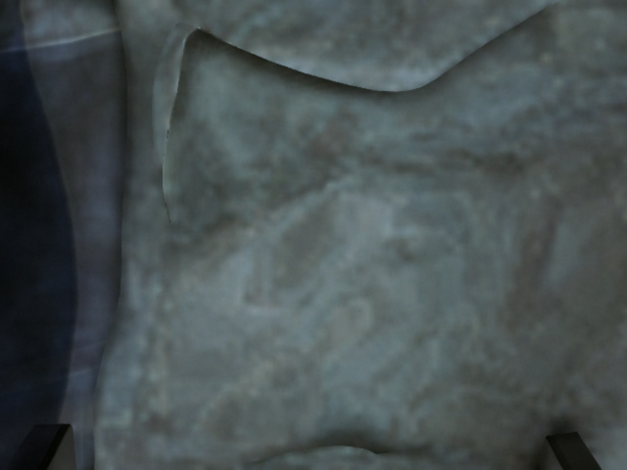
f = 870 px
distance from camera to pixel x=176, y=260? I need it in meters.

0.147 metres

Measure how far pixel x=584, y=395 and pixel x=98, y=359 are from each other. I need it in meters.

0.089 metres

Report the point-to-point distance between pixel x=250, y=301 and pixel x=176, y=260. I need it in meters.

0.014 metres

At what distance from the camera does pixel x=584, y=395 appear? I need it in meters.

0.154 metres

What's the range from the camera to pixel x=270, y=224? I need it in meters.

0.139 metres

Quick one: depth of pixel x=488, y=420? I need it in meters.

0.152 metres

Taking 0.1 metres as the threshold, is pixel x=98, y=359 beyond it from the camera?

Yes

